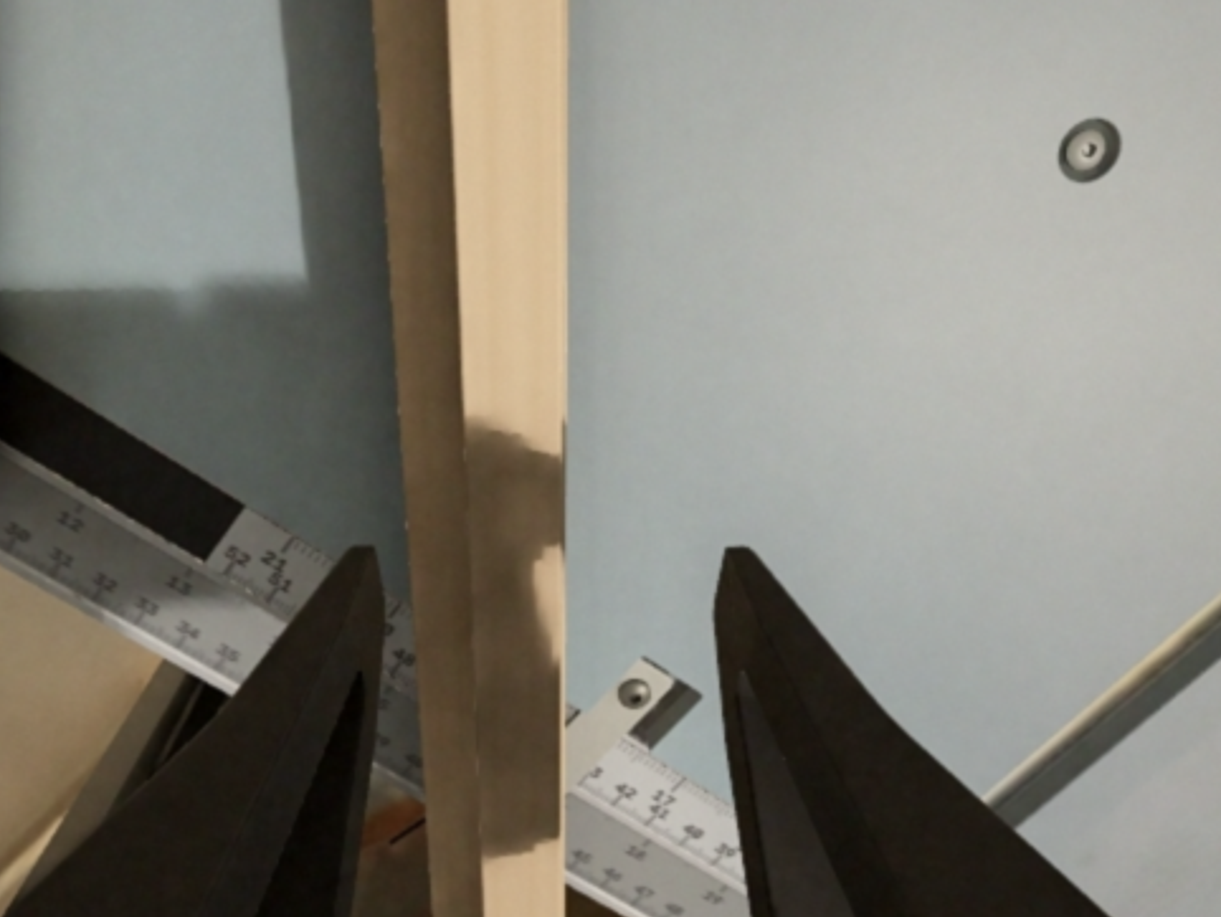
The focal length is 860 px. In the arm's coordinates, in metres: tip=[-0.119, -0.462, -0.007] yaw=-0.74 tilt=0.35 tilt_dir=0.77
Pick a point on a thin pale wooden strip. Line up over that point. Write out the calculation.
Thin pale wooden strip: at (515, 34)
Going straight down, the gripper lands at: (549, 562)
Gap right in the image ≈ -0.004 m
Gap up in the image ≈ 0.065 m
Image right, in the arm's axes = (cos(yaw), sin(yaw)) = (cos(-0.74), sin(-0.74)) = (0.738, -0.674)
Image up, in the arm's axes = (-sin(yaw), cos(yaw)) = (0.674, 0.738)
Move = gap right × image right + gap up × image up = -0.004 × (0.738, -0.674) + 0.065 × (0.674, 0.738) = (0.041, 0.051) m
Goal = tip + move = (-0.119, -0.462) + (0.041, 0.051) = (-0.078, -0.411) m
Length of the move = √(0.041² + 0.051²) = 0.065 m
Already lined up (within 0.02 m)? 0.065 ≥ 0.02, so no
